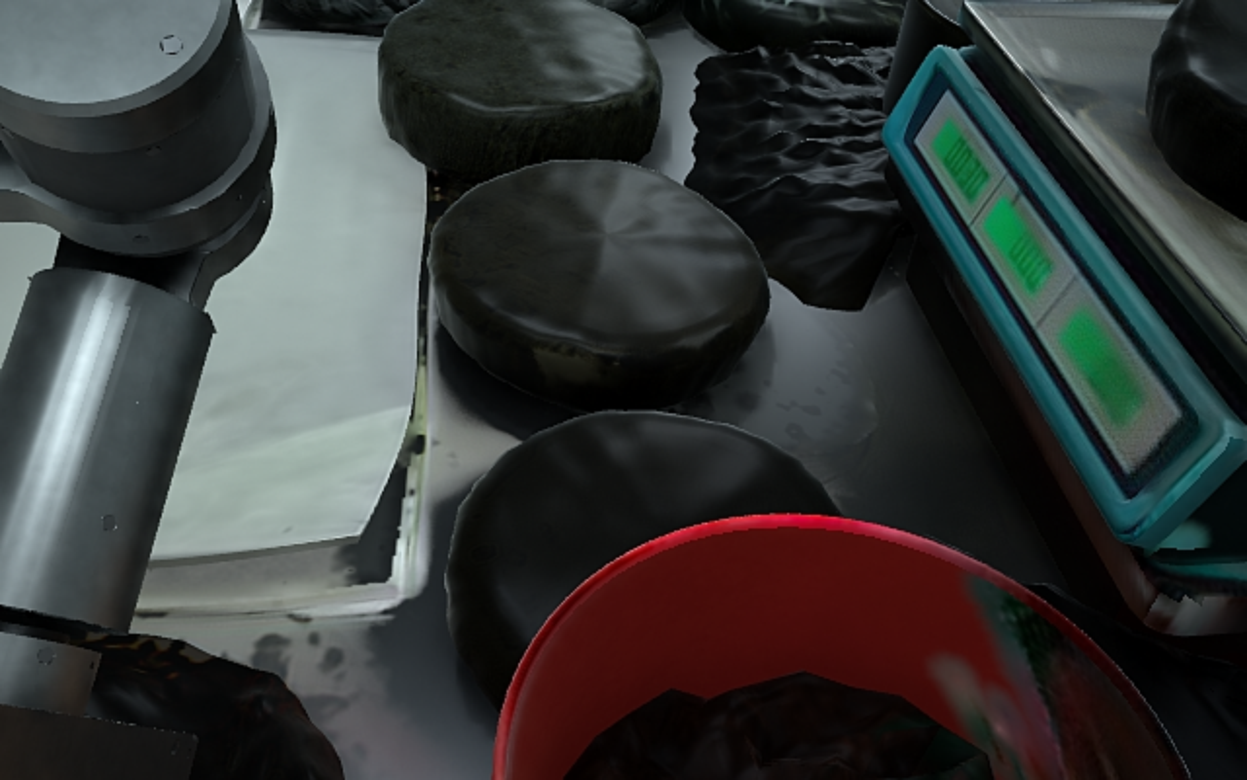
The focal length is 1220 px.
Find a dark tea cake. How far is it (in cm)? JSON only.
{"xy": [599, 264], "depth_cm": 64.4}
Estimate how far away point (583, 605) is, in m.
0.308
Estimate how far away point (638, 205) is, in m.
0.700
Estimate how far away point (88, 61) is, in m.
0.245
